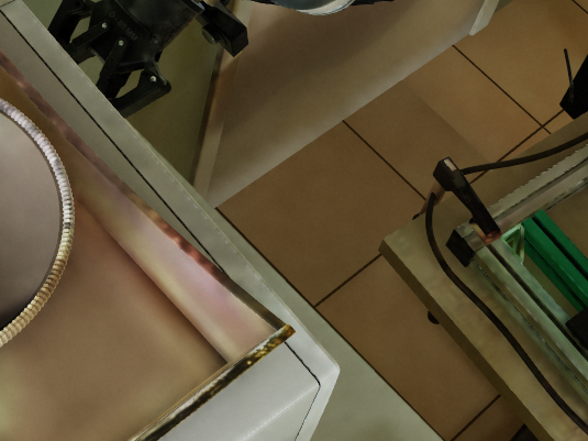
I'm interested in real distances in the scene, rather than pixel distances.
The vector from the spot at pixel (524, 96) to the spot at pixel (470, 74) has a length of 0.13 meters.
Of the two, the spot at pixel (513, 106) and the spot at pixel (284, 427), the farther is the spot at pixel (513, 106).
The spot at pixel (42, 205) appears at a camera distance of 0.93 meters.
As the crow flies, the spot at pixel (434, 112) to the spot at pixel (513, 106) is 0.19 meters.
